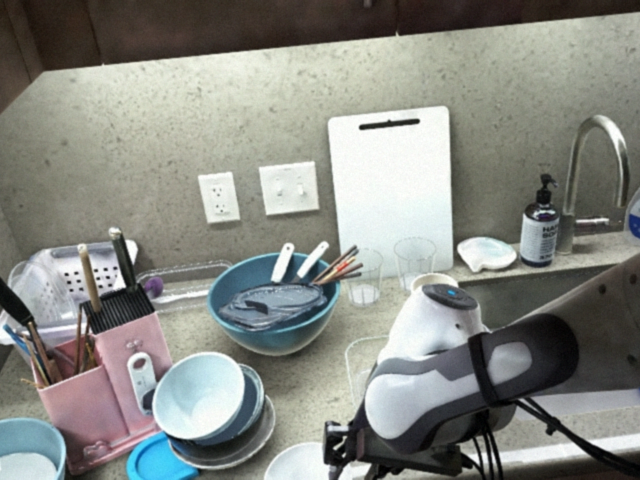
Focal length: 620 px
> How much is the distance from the hand soap bottle at x=540, y=222 to the spot at x=636, y=445?
19.8in
> From the camera, how far is the hand soap bottle at x=540, y=222?
51.6in
> How far does the camera sit from the small light blue bowl at x=199, y=414?
40.5in
> Is the spot at x=137, y=46 or is the spot at x=102, y=132 the farther one from the camera?
the spot at x=102, y=132
> Depth check: which is nearer the camera, the spot at x=229, y=376 or the spot at x=501, y=78?
the spot at x=229, y=376
